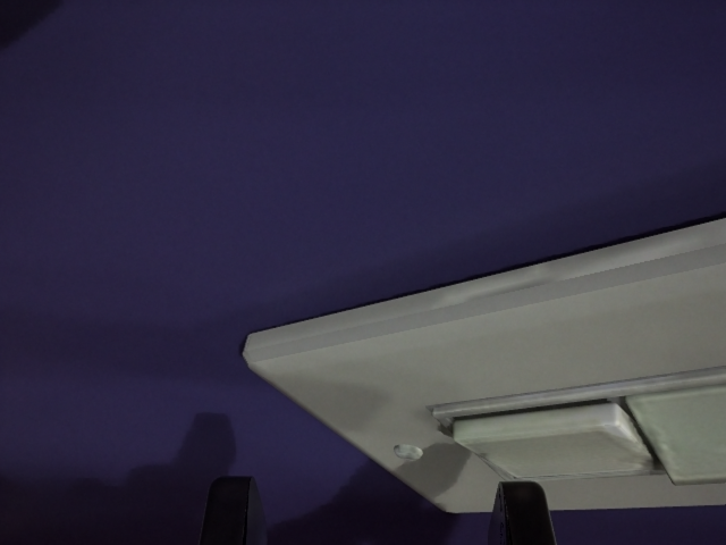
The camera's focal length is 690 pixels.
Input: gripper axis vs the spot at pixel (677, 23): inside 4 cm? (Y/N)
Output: N.
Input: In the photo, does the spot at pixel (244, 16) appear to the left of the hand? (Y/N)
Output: Y.
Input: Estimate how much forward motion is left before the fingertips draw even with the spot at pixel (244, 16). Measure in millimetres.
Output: Approx. 17 mm.
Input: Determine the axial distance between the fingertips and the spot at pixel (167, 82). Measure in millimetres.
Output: It's 21 mm.
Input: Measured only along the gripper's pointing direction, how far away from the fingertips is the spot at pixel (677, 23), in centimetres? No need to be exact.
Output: Around 1 cm forward.
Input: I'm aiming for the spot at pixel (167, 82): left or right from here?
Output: Left, I think.
